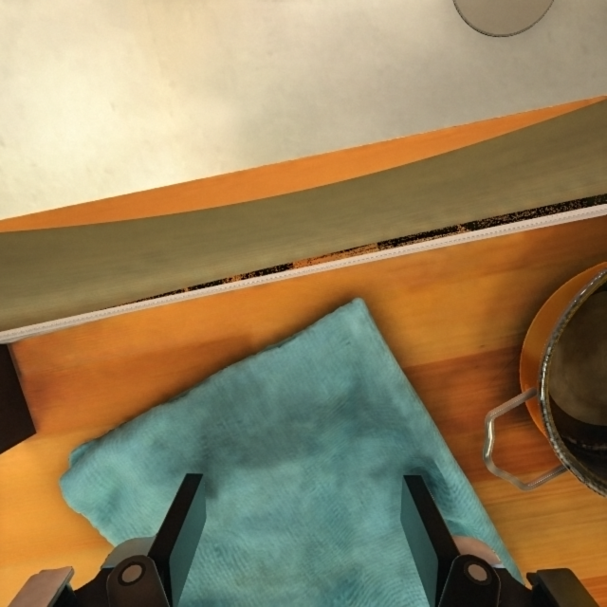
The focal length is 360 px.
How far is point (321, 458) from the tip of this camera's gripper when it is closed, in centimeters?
1.3

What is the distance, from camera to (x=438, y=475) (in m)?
0.141

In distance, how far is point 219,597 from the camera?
0.501 feet

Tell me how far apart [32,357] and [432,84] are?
2.488 ft

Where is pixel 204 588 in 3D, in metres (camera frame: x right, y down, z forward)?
(-0.042, 0.122, 0.153)

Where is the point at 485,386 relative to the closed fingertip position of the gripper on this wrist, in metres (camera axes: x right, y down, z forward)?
(0.080, -0.038, 0.006)

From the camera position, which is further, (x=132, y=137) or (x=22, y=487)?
(x=132, y=137)

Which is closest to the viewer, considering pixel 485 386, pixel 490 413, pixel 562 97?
pixel 490 413

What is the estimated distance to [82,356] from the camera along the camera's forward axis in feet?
0.516

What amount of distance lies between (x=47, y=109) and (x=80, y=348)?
0.767m

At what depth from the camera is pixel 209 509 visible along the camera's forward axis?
151mm

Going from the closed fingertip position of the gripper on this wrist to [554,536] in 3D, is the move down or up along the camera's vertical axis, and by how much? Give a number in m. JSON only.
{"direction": "down", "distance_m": 0.034}

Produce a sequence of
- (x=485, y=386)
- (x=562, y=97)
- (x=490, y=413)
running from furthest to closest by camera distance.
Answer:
(x=562, y=97) → (x=485, y=386) → (x=490, y=413)

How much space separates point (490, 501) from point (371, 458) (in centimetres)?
6.4

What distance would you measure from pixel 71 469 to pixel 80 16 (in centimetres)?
84.9

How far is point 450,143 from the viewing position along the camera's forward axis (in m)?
0.143

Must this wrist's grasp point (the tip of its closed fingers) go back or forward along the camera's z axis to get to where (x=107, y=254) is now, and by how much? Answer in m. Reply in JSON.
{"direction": "back", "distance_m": 0.127}

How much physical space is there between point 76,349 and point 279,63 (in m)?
0.695

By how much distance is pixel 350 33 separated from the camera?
65.9 centimetres

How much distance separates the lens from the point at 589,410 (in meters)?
0.156

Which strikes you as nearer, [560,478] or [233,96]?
[560,478]

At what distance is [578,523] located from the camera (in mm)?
166

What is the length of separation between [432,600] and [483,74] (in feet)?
2.665

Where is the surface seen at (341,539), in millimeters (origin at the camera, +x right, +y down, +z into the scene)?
(17, 103, 157)

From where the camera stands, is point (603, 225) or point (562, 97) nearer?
point (603, 225)

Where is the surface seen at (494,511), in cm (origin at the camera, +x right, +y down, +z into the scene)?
(8.8, 9.6, 16.5)

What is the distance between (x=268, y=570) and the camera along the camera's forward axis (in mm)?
154
